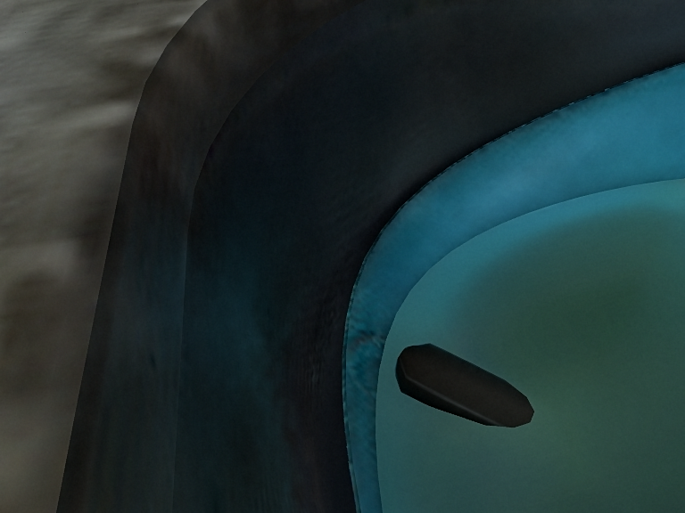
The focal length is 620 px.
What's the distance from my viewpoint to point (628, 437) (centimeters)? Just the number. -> 14.1
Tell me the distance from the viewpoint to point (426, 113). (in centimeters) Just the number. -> 19.2
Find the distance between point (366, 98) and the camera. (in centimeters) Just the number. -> 17.6
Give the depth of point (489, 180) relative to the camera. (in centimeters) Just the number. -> 20.4
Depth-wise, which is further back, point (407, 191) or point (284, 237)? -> point (407, 191)
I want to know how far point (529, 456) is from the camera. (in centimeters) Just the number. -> 14.3
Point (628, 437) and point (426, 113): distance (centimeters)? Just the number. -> 10.8
